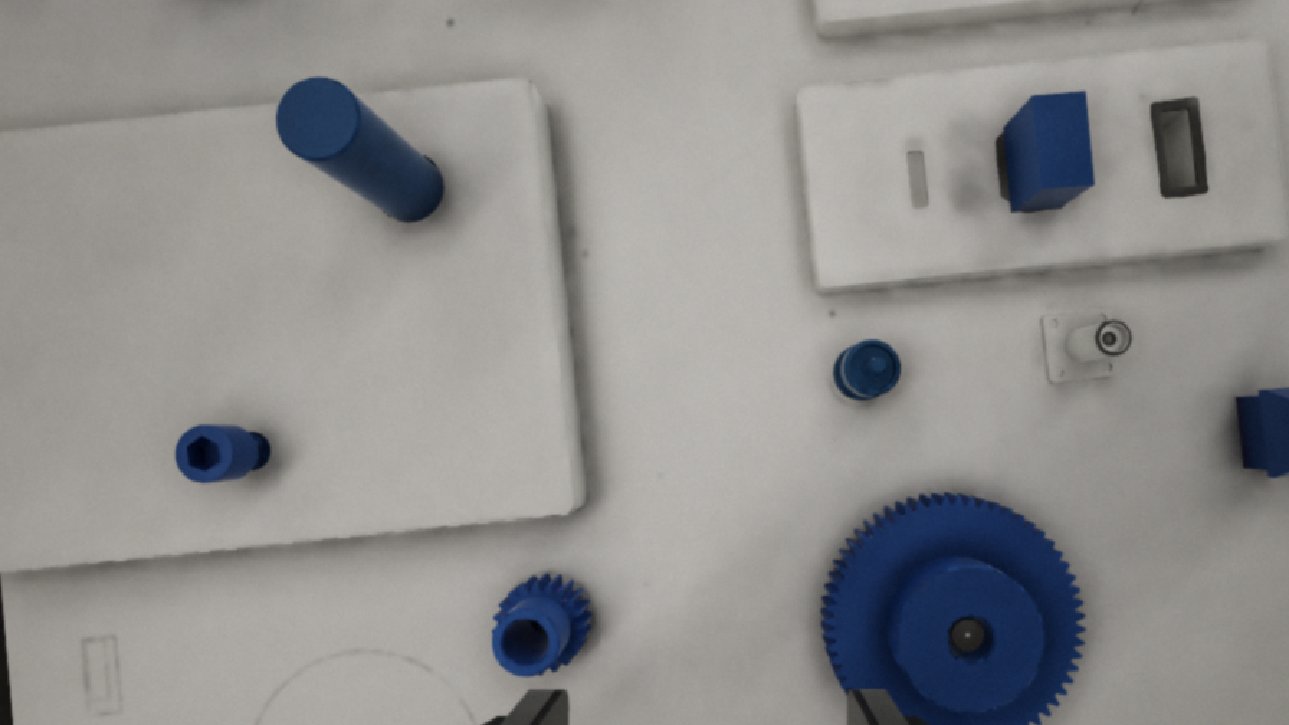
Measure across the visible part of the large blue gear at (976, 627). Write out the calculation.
True size ≈ 6.3 cm
Opposite edges: (841, 556), (1073, 679)
Apparent size = √((1073 − 841)² + (679 − 556)²) = 263 px
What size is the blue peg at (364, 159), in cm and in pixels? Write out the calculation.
True size ≈ 3.8 cm
Opposite edges: (286, 90), (427, 215)
Apparent size = √((427 − 286)² + (215 − 90)²) = 188 px
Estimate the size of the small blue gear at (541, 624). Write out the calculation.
True size ≈ 2.7 cm
Opposite edges: (501, 665), (579, 588)
Apparent size = √((579 − 501)² + (665 − 588)²) = 110 px
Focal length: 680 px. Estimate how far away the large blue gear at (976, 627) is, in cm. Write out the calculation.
Distance = focal length × true size / apparent size = 680 × 6.3 / 263 = 16.3 cm
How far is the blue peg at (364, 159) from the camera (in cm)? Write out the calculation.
Distance = focal length × true size / apparent size = 680 × 3.8 / 188 = 13.7 cm
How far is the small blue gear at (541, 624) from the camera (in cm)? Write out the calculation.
Distance = focal length × true size / apparent size = 680 × 2.7 / 110 = 16.7 cm
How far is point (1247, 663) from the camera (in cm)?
17.3
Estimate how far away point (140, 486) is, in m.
0.16
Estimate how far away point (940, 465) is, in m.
0.17
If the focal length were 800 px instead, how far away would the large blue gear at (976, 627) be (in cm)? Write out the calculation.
Distance = focal length × true size / apparent size = 800 × 6.3 / 263 = 19.2 cm
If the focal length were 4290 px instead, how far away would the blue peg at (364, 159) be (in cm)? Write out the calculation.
Distance = focal length × true size / apparent size = 4290 × 3.8 / 188 = 86.7 cm
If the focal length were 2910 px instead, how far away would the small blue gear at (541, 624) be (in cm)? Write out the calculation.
Distance = focal length × true size / apparent size = 2910 × 2.7 / 110 = 71.4 cm
